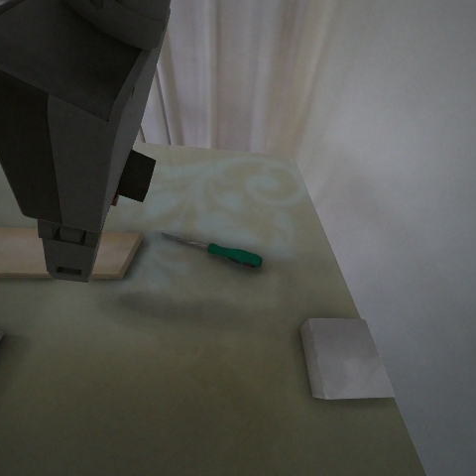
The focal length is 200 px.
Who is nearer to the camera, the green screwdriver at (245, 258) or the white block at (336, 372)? white block
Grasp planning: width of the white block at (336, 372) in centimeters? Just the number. 9.4
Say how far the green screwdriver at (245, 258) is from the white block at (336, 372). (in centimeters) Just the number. 19.7
